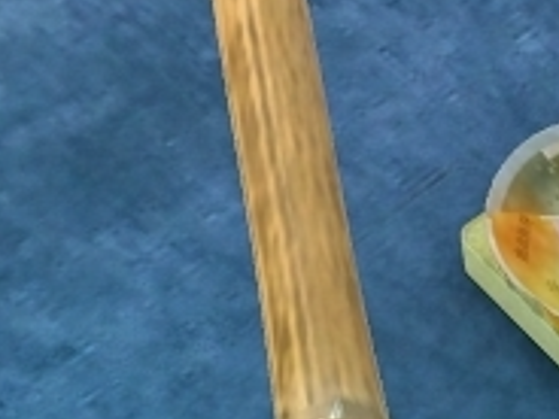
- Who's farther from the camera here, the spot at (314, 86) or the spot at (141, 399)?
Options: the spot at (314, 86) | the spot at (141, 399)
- the spot at (141, 399)
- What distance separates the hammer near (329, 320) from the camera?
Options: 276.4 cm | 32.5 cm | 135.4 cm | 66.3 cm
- 32.5 cm
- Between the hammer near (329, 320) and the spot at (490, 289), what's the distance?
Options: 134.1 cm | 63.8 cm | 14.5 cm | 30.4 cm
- 30.4 cm
